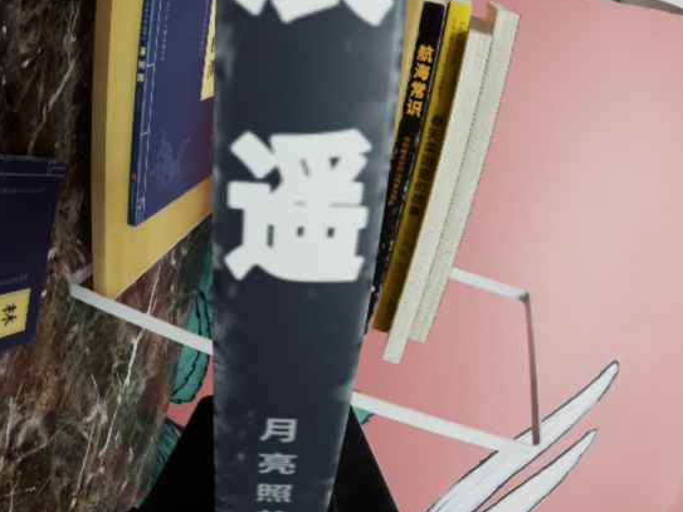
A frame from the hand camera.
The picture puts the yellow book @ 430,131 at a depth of 295 mm.
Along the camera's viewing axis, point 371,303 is 348 mm out.
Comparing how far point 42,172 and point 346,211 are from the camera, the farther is point 42,172.
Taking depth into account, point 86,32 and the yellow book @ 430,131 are 227 mm apart.
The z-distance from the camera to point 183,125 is 398 mm.
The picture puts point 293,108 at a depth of 32 mm.
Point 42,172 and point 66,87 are 58 mm apart.
